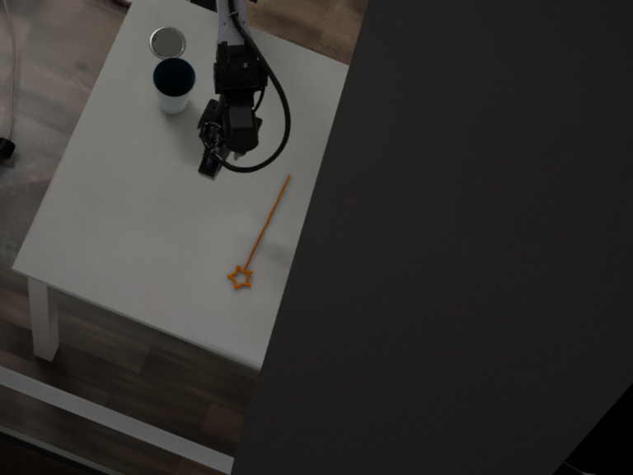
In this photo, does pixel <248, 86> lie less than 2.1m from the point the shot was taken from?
No.
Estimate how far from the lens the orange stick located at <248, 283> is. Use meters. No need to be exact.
Depth: 4.5m.
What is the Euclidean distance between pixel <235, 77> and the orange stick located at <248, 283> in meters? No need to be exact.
Best guess: 0.5m.
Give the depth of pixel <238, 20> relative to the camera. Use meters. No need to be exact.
4.2m from the camera.
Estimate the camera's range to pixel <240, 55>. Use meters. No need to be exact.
I'd say 4.2m.
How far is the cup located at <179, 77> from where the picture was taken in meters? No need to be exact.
Depth: 4.6m.
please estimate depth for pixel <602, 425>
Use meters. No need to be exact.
4.8m from the camera.
